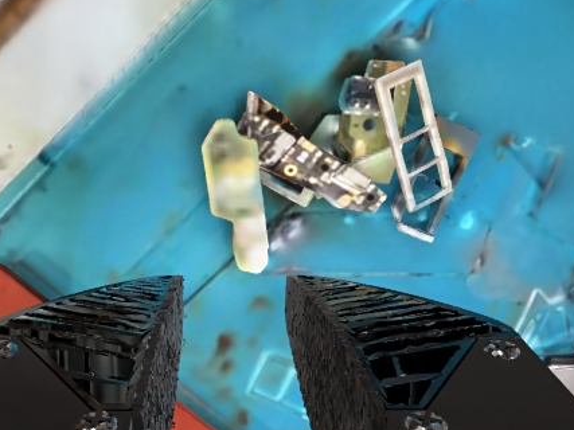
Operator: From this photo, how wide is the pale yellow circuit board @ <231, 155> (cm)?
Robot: 1.4 cm.
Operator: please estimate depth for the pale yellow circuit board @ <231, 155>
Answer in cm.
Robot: 19.1 cm.
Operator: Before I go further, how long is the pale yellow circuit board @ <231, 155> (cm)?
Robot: 4.4 cm.
